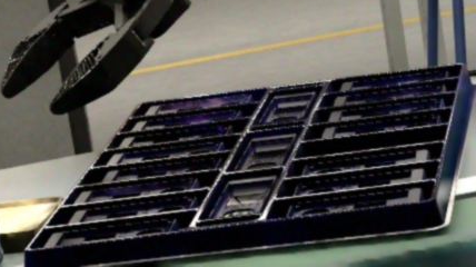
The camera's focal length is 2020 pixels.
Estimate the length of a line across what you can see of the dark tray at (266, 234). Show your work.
Actual size ~ 33.3 cm
Edge pixels: (72, 188), (464, 144)
Size in the image = sqrt((464 - 72)**2 + (188 - 144)**2) = 394 px
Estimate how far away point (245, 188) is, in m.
1.657
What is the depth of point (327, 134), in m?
1.765
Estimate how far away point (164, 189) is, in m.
1.697
